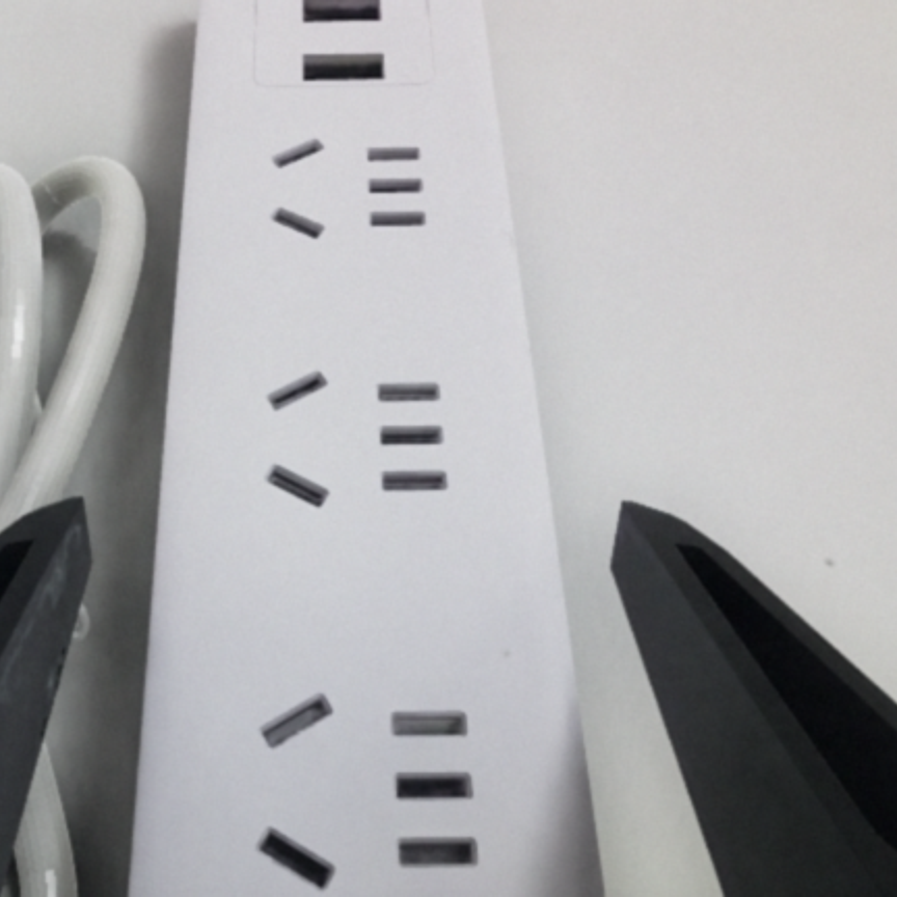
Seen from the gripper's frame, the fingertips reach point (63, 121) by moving 5.5 centimetres to the left, 2.8 centimetres up and 11.1 centimetres forward.
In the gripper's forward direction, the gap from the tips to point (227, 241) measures 4.3 centimetres.
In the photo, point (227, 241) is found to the left of the gripper.
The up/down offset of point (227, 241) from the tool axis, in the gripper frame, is 2.7 centimetres up.
